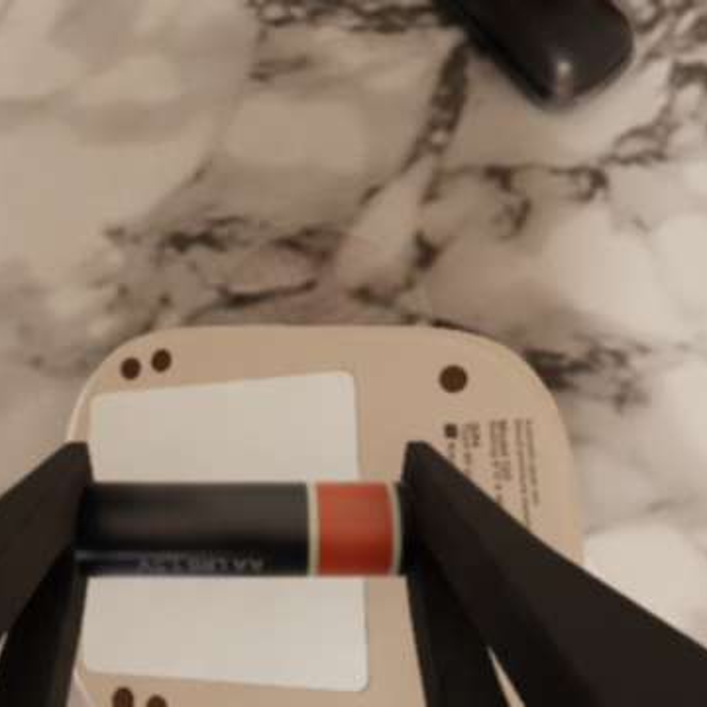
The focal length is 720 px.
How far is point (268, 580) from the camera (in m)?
0.16
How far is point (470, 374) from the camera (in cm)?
15.1
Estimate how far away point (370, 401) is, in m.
0.16
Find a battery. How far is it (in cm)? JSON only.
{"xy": [311, 515], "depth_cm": 10.2}
